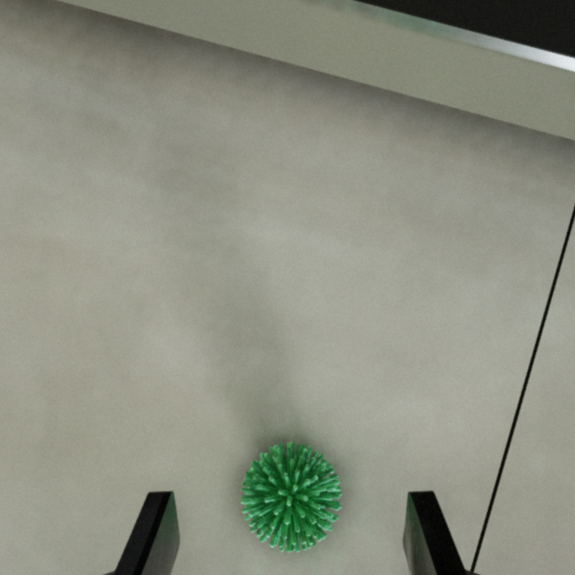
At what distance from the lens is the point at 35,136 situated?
225 mm

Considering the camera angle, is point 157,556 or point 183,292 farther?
point 183,292

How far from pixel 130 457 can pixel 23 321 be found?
0.260 ft

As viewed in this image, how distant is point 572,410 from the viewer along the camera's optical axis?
20.0 centimetres

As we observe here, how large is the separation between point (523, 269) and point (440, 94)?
8.8 centimetres

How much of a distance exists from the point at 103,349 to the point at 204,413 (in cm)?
5.5

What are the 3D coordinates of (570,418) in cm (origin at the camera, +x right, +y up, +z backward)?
(12.6, -5.8, -19.9)

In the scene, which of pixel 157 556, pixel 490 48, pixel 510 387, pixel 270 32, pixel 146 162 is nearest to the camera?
pixel 157 556

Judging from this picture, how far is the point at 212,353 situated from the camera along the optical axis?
20.6 centimetres

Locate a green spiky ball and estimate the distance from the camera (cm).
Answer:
(296, 506), 16.5 cm

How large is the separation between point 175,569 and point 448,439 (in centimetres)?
12.9

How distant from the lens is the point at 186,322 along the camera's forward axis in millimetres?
209

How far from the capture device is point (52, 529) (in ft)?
0.638

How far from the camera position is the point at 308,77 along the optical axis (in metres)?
0.229

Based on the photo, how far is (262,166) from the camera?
0.221m

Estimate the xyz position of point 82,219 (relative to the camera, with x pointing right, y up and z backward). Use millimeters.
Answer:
(-97, 32, -218)

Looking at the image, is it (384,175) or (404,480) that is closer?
(404,480)

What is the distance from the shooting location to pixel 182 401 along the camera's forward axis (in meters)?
0.203
